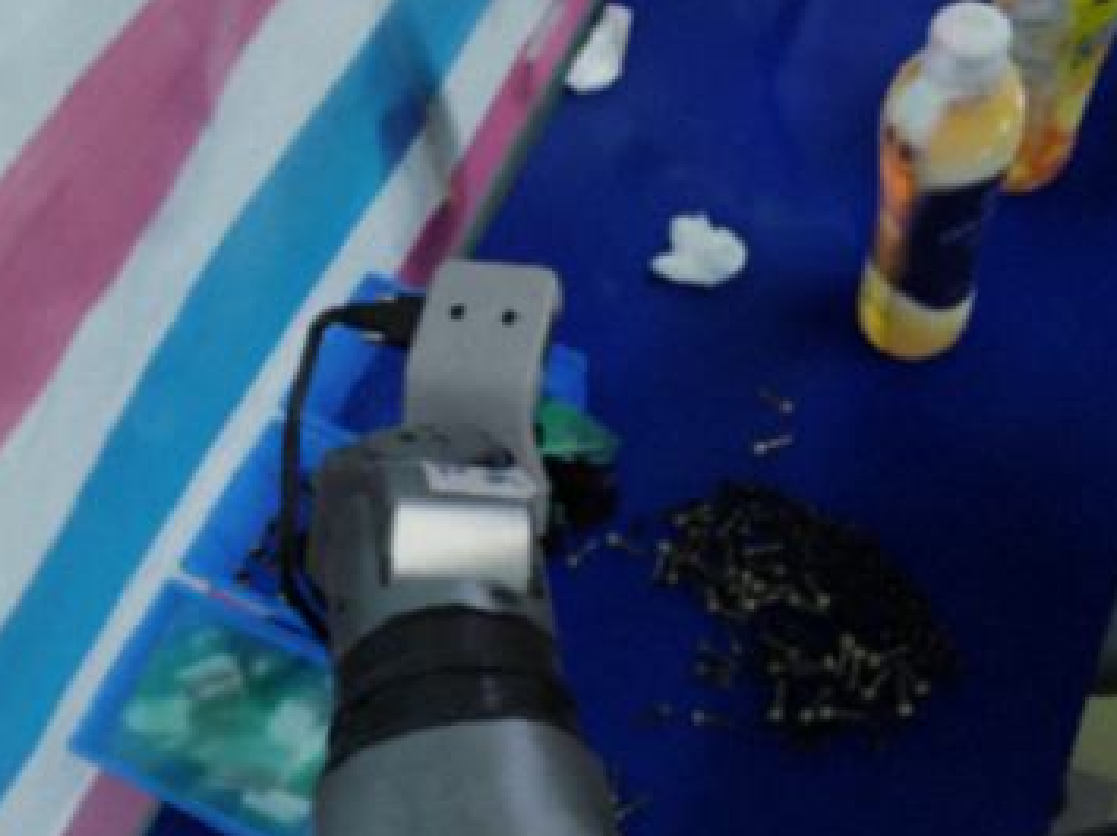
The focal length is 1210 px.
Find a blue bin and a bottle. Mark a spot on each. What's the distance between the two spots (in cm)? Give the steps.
Blue bin: pixel (171, 597), depth: about 60.0 cm
Bottle: pixel (941, 137), depth: about 48.3 cm
Difference across the image: about 39.4 cm
Depth difference = 60.0 - 48.3 = 11.7 cm
Distance = sqrt(difference across the image^2 + depth difference^2) = sqrt(39.4^2 + 11.7^2) = 41.1 cm
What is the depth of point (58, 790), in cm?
60.2
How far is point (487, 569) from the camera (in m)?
0.311
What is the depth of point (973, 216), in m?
0.529
